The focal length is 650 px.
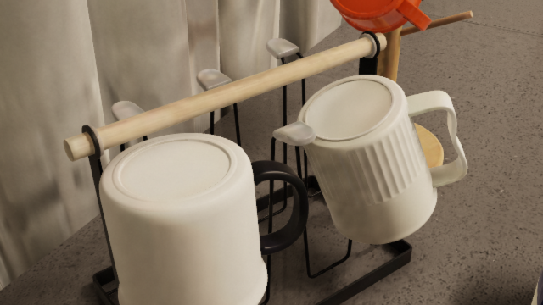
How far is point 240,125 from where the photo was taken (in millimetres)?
717

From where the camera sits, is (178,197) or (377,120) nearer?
(178,197)

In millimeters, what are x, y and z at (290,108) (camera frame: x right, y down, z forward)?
(22, -50, 747)

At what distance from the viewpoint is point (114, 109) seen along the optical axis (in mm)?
427

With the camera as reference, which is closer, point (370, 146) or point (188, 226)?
point (188, 226)

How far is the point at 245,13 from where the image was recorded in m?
0.710

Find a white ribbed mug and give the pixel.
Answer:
(391, 190)

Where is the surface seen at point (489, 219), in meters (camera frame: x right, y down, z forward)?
(0.195, 0.060, 0.579)

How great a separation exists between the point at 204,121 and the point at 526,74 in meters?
0.408

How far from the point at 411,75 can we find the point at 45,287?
506 millimetres

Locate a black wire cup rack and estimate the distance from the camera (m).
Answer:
(79, 147), 0.364 m

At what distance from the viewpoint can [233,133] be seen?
704 millimetres

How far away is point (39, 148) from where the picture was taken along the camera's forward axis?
0.523 meters

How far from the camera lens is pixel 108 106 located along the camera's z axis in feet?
2.112

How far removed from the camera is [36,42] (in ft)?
1.527

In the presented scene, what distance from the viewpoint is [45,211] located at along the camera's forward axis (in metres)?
0.568

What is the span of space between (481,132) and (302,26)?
11.50 inches

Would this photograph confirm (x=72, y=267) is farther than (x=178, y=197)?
Yes
